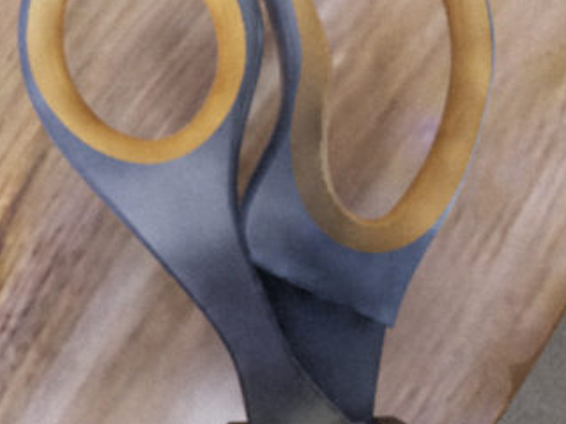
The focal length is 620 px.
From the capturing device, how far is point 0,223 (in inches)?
6.79

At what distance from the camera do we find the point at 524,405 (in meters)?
1.02

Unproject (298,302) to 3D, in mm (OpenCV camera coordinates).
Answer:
(3, 15, 102)

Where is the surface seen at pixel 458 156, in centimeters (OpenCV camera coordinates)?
(2.9, -0.9, 10.0)

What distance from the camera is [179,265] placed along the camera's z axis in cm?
9.6

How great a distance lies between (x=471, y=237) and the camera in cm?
17.6

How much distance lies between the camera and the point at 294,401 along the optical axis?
0.318ft

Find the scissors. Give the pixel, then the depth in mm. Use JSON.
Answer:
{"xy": [290, 302], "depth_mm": 102}

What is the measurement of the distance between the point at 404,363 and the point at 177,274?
0.319ft

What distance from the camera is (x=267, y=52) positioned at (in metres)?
0.18

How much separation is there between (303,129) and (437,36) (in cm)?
10.6

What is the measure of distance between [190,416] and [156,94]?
0.09 metres

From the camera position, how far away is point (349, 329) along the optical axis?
103 millimetres

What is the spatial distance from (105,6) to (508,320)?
0.508 feet

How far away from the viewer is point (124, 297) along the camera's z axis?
0.561ft
